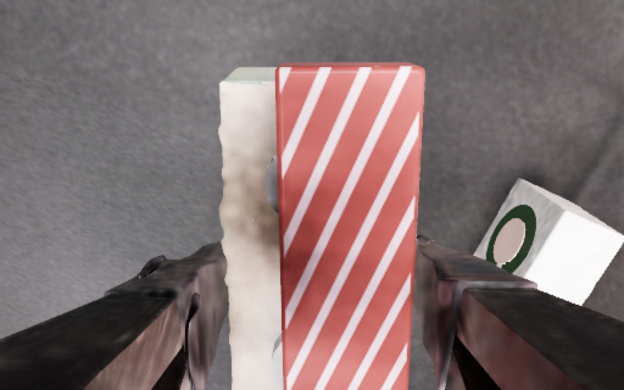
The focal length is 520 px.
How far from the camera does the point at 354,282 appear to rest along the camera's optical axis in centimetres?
8.5

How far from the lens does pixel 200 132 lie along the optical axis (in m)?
0.177

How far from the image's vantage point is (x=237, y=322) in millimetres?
101

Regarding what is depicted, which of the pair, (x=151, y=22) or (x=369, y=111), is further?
(x=151, y=22)

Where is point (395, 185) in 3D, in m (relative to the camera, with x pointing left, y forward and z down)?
(-0.013, 0.080, -0.001)

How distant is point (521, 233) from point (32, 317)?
0.178 metres

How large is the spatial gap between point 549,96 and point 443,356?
0.119m

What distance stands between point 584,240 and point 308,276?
0.332 feet

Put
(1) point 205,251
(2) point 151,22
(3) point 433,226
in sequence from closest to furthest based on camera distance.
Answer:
(1) point 205,251 → (2) point 151,22 → (3) point 433,226

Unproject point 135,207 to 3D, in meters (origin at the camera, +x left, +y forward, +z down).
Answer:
(0.062, 0.184, 0.005)

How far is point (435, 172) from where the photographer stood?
0.593ft

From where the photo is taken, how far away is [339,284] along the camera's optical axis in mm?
85

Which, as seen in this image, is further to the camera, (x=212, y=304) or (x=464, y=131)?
(x=464, y=131)

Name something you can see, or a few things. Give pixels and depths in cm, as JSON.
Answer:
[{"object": "striped box", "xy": [333, 166], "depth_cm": 7.9}]

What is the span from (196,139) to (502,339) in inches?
5.24

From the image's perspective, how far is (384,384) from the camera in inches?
3.56

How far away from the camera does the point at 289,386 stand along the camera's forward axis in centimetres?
9.0

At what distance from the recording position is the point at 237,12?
166 millimetres
